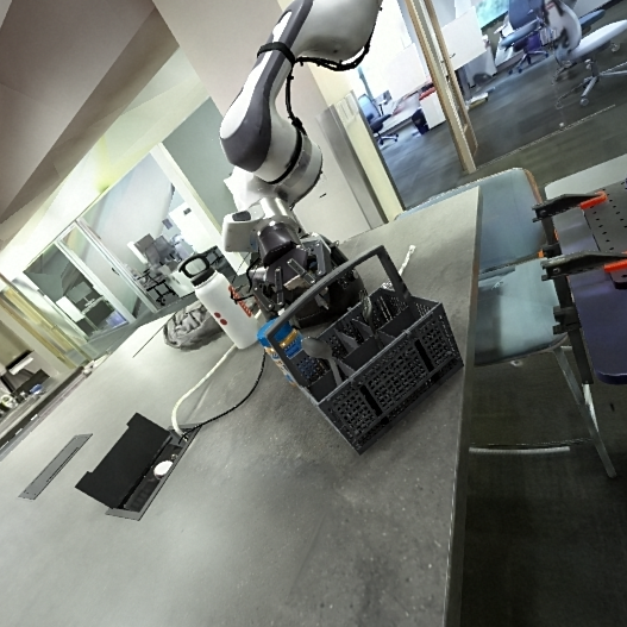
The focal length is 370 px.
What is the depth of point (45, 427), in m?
1.55
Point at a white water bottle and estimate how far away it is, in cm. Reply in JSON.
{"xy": [236, 325], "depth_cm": 99.2}
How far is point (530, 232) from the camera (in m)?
1.18
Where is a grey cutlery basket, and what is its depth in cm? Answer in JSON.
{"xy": [387, 401], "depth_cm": 50.7}
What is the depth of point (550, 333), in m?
0.96
